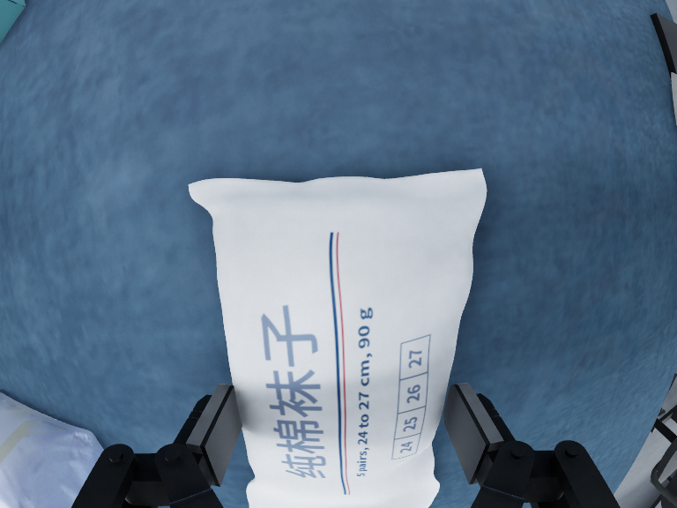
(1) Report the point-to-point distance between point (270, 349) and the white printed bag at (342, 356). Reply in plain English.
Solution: Roughly 0.024 m in a straight line.
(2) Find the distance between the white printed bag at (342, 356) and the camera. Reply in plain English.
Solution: The depth is 0.097 m.
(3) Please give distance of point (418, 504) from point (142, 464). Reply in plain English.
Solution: 0.164 m or so.
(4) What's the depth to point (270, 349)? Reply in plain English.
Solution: That's 0.098 m.
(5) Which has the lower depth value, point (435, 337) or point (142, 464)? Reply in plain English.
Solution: Point (142, 464), it seems.
